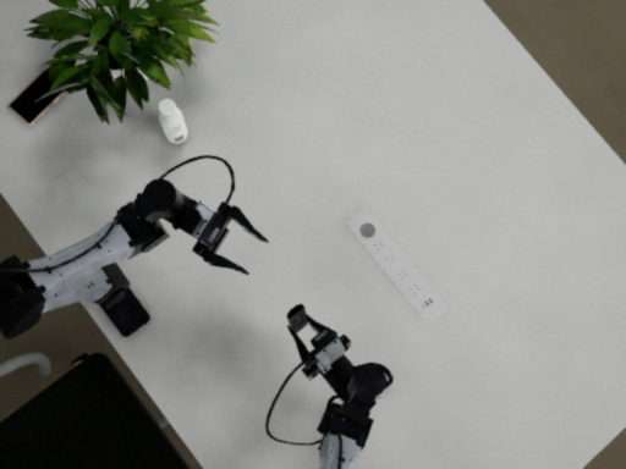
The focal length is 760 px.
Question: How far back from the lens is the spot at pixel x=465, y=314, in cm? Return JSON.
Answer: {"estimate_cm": 166}

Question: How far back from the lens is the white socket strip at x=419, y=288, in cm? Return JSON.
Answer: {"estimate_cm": 167}

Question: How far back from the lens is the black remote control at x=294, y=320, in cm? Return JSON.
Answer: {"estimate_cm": 136}

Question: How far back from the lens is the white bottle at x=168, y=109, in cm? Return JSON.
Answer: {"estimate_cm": 155}

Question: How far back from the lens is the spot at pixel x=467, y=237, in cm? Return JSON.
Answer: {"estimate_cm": 170}

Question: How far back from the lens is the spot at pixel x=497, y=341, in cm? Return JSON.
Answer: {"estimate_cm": 165}

